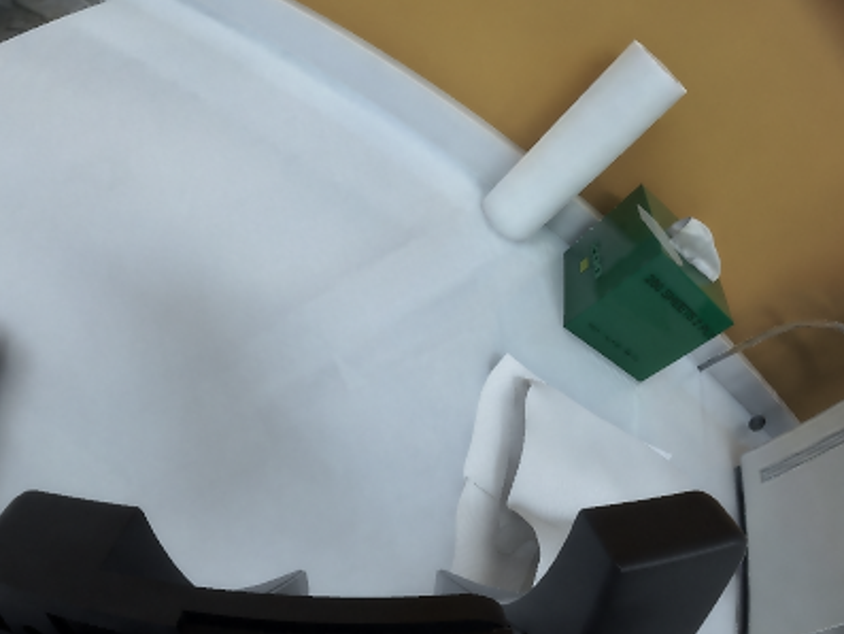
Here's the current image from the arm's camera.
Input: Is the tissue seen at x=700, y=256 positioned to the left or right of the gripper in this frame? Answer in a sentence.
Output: To grasp the tissue seen at x=700, y=256, the jaws have to slide right.
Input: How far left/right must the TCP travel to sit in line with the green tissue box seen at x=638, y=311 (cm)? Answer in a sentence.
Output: To be in line with the green tissue box seen at x=638, y=311, the fingertips should slide 22.8 cm to the right.
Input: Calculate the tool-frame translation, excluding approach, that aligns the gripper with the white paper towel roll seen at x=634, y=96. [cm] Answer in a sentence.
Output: The in-plane displacement from the gripper axis to the white paper towel roll seen at x=634, y=96 amounts to 20.4 cm to the right and 18.5 cm up.
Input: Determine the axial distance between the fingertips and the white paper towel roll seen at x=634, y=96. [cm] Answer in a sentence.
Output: The fingertips would draw even with the white paper towel roll seen at x=634, y=96 after a forward move of 24.7 cm.
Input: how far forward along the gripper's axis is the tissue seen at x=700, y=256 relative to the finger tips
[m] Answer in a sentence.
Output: The gripper's remaining advance to be level with the tissue seen at x=700, y=256 is 0.238 m.
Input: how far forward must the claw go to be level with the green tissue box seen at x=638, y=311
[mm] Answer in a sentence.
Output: The green tissue box seen at x=638, y=311 lies ahead of the gripper tips, along the gripper axis, by 250 mm.
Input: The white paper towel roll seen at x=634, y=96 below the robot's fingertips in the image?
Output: No.
